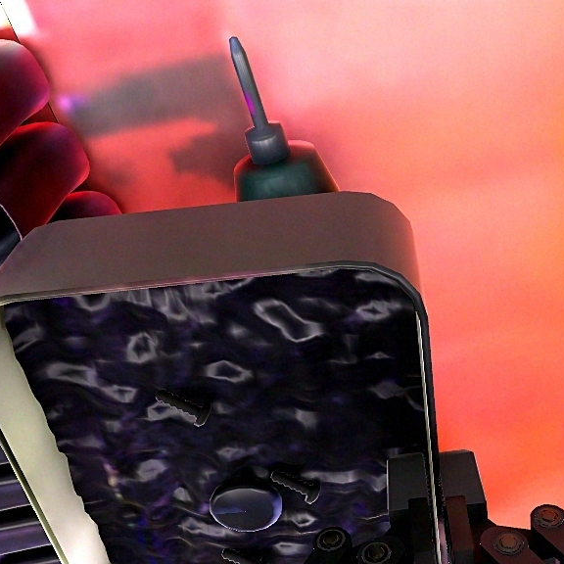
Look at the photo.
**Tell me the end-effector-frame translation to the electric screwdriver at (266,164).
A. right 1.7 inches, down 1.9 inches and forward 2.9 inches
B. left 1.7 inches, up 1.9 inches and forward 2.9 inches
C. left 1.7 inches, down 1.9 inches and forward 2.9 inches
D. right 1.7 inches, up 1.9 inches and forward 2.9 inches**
B

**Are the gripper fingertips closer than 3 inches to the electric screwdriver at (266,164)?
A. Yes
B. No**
B

